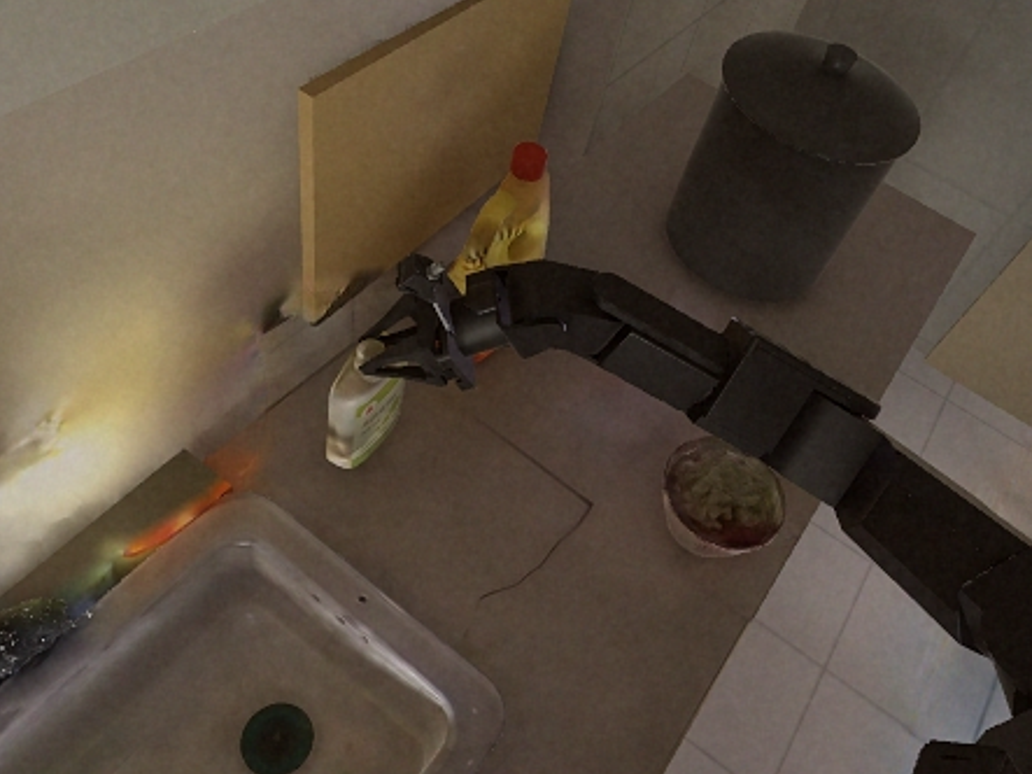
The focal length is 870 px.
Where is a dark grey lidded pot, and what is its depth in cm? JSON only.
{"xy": [783, 96], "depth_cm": 106.1}
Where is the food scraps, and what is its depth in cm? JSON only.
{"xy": [732, 495], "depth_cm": 95.7}
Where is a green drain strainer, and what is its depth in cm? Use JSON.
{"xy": [292, 730], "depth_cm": 88.7}
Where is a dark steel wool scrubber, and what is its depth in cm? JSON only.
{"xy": [40, 616], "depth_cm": 73.5}
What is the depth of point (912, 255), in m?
1.395
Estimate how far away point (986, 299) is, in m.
2.206
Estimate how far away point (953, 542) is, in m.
0.628
